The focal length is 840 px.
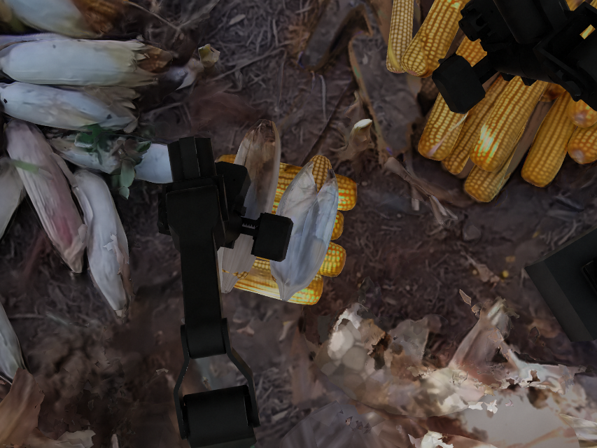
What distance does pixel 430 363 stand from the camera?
4.299ft

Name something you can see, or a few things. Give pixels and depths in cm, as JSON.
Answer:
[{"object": "narrow white unshucked ear", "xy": [99, 194], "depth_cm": 128.9}, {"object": "pale husks", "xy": [341, 353], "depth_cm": 130.8}, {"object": "pinkish unshucked ear", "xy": [28, 145], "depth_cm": 125.4}]

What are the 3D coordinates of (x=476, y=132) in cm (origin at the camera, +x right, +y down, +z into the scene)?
(28.2, -14.4, 133.2)

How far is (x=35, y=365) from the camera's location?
125.3cm

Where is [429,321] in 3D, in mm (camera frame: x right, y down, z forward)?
(209, 156, 1348)

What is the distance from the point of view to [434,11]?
1.29 metres

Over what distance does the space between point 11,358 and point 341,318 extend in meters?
0.48

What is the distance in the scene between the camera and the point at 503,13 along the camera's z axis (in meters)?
0.89

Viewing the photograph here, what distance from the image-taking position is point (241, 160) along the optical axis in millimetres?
1237

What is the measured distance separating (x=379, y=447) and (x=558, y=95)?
614 millimetres

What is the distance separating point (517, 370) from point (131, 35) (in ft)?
2.51

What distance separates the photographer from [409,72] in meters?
1.30

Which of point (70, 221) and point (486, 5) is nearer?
point (486, 5)

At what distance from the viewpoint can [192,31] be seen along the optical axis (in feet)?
4.27

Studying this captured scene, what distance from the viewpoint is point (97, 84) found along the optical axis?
126.2 cm

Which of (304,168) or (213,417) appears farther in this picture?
(304,168)

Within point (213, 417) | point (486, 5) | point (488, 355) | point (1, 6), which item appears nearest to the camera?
point (213, 417)

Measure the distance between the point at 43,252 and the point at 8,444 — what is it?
32.0 cm
